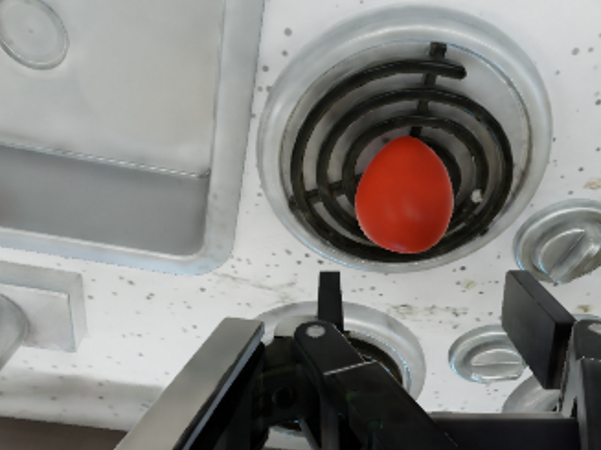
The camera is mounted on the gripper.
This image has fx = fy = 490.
* **range offset the point at <511, 210> behind the point at <513, 419>:** 13.8 cm.
* **range offset the hob knob @ <576, 254> behind the point at <311, 393>:** 11.8 cm.
* **range offset the point at <100, 239> behind the point at <566, 423>:** 18.0 cm.
* **camera range to the point at <83, 179>:** 29.8 cm.
